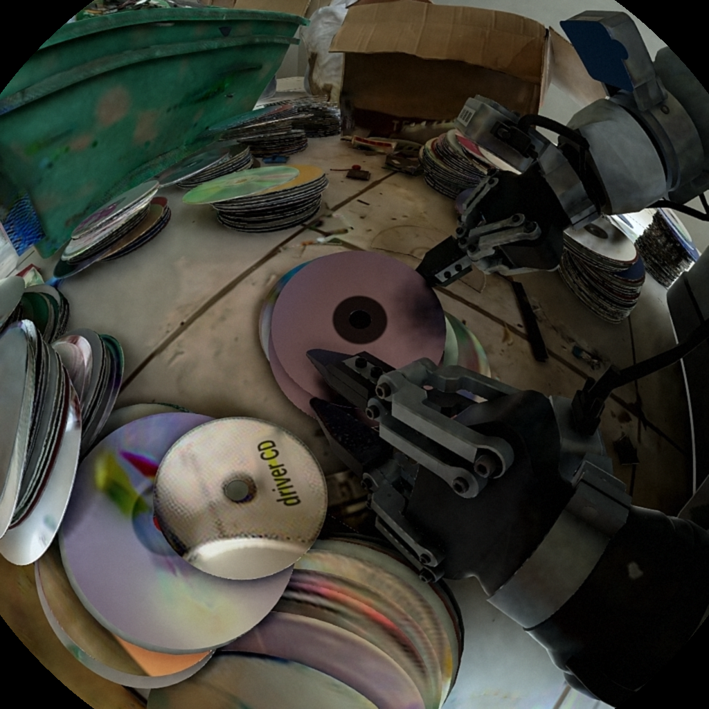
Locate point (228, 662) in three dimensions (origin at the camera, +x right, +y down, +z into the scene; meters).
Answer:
(-0.054, 0.132, 0.073)

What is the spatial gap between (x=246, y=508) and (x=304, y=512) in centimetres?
2.5

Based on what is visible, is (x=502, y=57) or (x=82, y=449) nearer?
(x=82, y=449)

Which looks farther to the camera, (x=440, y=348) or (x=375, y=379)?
(x=440, y=348)

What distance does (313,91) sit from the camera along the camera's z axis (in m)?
0.65

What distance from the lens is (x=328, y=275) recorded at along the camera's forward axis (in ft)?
0.70

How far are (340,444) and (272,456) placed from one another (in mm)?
35

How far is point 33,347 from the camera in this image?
9.7 cm

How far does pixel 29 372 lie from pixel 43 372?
13 mm

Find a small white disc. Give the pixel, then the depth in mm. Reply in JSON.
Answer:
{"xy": [248, 552], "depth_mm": 97}

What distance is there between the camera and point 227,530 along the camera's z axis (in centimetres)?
10.2

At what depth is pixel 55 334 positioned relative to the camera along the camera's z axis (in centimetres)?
17.3

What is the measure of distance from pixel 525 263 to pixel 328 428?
0.509 ft

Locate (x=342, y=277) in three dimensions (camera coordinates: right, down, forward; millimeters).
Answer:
(-9, -56, 214)

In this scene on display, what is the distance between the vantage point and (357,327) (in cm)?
20.6

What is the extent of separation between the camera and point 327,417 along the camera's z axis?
16.7cm

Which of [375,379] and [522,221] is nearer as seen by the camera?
[375,379]

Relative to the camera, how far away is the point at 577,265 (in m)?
0.28
